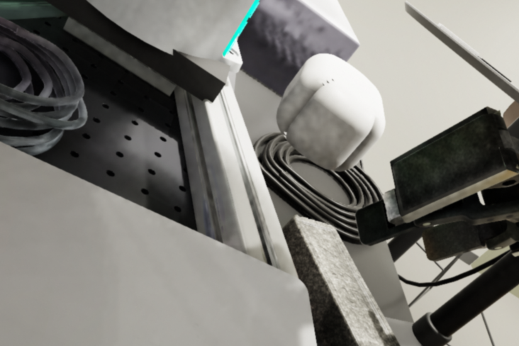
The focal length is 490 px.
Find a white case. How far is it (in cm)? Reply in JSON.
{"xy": [348, 122], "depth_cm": 48.5}
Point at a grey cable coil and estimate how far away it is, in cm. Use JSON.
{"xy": [14, 37], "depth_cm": 34.8}
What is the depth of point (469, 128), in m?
0.22
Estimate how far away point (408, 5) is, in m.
1.52
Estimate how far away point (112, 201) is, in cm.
23.0
